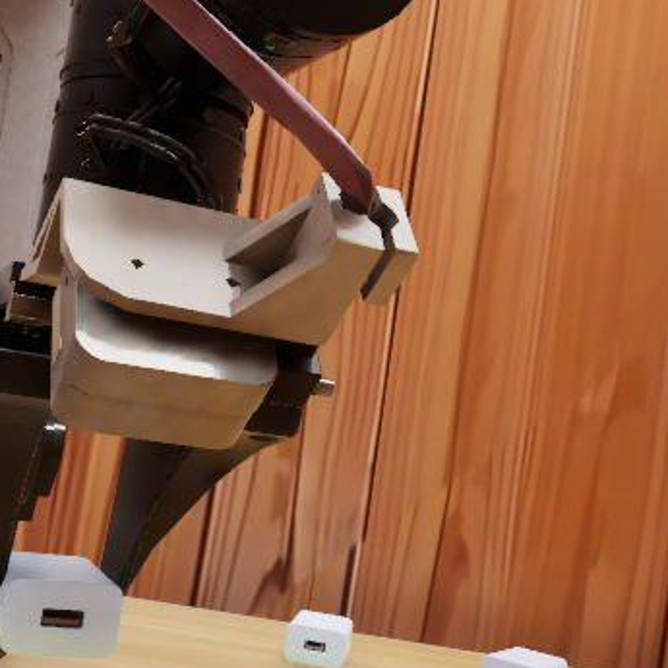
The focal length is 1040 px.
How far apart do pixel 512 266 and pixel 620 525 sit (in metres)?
0.223

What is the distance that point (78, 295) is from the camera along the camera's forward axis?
200 mm

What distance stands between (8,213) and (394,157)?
0.432 meters

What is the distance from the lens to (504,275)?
85.8 centimetres

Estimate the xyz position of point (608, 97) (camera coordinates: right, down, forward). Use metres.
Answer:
(0.223, -0.192, 0.871)

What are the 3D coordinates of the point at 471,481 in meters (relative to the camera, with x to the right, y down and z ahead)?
(0.109, 0.118, 0.844)

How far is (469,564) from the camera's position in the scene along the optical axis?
83.8cm

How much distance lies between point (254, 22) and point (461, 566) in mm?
673

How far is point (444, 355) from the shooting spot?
0.852 meters

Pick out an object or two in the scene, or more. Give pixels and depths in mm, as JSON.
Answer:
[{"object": "white plug", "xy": [64, 620], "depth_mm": 311}]

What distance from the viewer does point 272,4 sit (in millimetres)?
218

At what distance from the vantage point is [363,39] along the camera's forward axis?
2.861 ft

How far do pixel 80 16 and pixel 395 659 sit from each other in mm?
502

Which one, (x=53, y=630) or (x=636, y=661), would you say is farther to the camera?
(x=636, y=661)

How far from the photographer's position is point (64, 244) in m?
0.200

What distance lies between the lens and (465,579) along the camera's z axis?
837 millimetres
